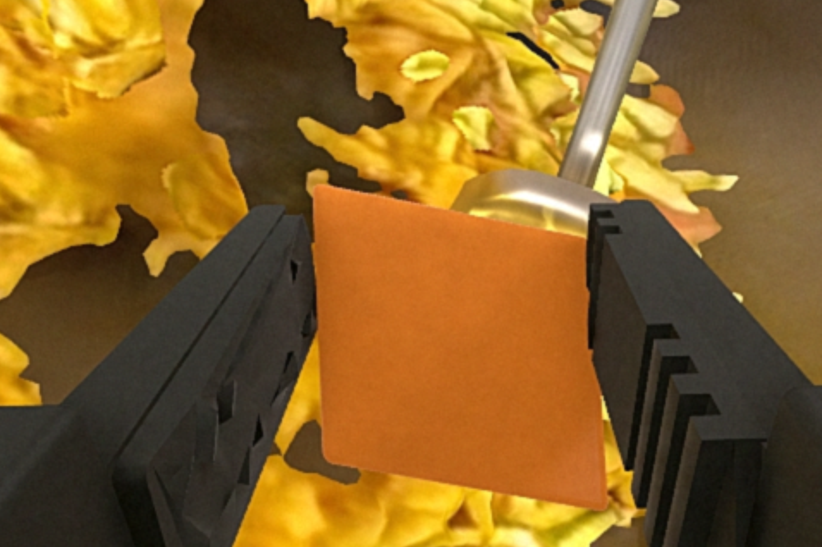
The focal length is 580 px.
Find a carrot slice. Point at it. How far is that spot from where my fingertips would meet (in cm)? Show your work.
Where the fingertips would meet: pixel (455, 265), depth ≈ 7.0 cm
Carrot slice: pixel (497, 350), depth ≈ 6.8 cm
Ahead = object depth − fingertip depth = 6.8 − 7.0 = -0.2 cm
Right of the fingertips ≈ 0.5 cm
Down from the fingertips ≈ 1.0 cm
Distance = √(ahead² + right² + down²) = √((-0.2)² + 0.5² + 1.0²) = 1.1 cm
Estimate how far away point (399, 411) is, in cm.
6.7
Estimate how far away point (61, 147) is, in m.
0.254
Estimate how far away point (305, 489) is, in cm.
20.5
